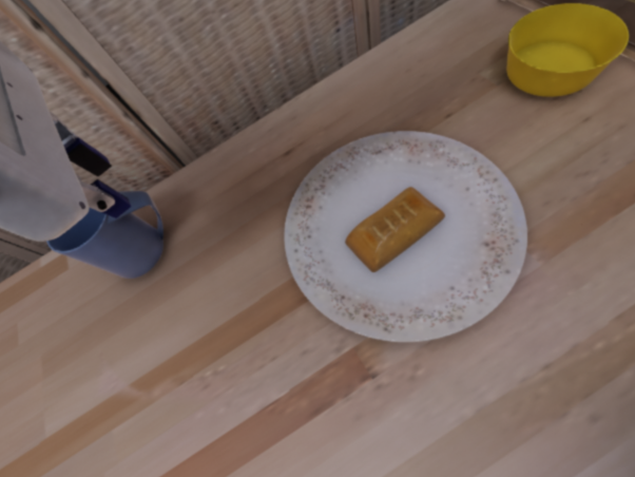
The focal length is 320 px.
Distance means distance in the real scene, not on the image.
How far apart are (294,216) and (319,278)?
84 millimetres

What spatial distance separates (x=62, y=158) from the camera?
0.719 feet

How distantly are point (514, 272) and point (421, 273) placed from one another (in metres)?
0.083

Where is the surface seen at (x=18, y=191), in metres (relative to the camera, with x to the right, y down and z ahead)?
(-0.162, -0.025, 0.170)

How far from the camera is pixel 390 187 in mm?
385

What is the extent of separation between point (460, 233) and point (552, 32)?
311 mm

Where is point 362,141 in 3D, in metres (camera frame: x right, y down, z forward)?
(0.058, -0.123, 0.405)

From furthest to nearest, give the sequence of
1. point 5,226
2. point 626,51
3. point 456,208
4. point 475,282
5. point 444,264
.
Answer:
point 626,51 > point 456,208 > point 444,264 > point 475,282 > point 5,226

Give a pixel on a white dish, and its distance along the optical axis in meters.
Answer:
[354, 174], 0.399 meters

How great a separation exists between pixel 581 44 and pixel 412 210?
32.5 centimetres

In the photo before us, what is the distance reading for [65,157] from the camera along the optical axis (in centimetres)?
22.5

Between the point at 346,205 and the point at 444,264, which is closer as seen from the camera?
the point at 444,264

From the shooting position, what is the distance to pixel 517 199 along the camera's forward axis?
1.076ft

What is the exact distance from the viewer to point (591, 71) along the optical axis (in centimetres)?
34.9

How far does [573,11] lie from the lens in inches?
15.38

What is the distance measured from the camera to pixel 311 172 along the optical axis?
0.402m

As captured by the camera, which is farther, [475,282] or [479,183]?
[479,183]

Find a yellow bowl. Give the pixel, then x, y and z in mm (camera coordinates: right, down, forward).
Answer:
[556,65], at (305, -219, 406)

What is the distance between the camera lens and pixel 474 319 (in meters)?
0.291
